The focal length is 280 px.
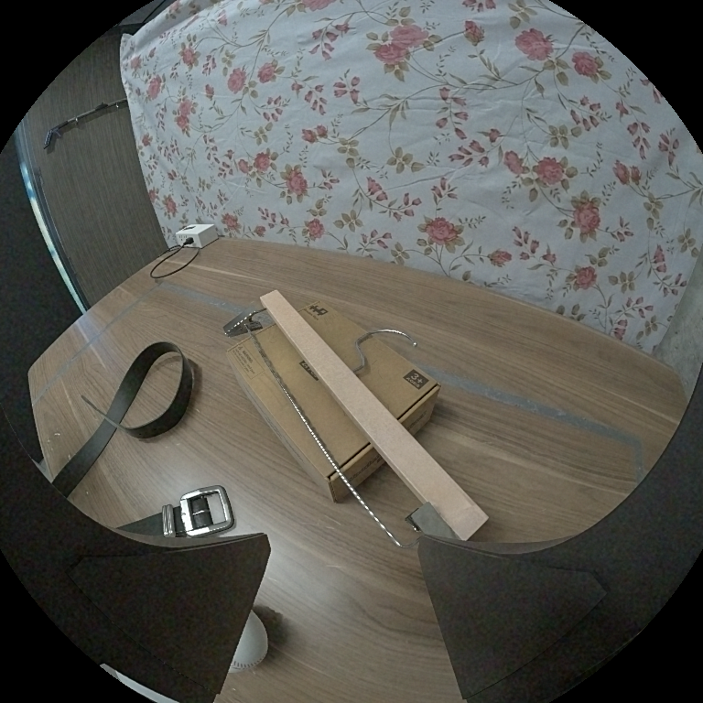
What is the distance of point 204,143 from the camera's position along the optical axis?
0.528m

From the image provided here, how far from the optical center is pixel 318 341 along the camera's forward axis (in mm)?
288

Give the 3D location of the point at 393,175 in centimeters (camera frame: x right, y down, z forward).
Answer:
(7.8, -33.2, 44.7)

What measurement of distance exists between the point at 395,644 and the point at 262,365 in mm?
308

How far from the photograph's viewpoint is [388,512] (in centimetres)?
23.6

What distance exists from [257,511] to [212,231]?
798mm

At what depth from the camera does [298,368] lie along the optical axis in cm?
28.1

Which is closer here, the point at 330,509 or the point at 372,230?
the point at 330,509

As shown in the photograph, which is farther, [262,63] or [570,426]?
[262,63]

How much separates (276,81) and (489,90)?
412 millimetres

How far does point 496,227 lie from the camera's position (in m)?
0.428

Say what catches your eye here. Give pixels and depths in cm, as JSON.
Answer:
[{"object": "black belt", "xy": [146, 430], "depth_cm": 27.7}, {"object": "wooden hanger", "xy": [425, 481], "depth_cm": 18.2}, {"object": "white power adapter box", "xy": [200, 233], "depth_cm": 69.3}]

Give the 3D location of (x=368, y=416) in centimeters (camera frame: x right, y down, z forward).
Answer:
(1.4, 5.3, 22.5)

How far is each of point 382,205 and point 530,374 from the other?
412mm

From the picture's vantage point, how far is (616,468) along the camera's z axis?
22.1 cm

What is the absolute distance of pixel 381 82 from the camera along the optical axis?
0.321m

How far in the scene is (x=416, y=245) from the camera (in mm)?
529

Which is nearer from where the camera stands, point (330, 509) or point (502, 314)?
point (330, 509)
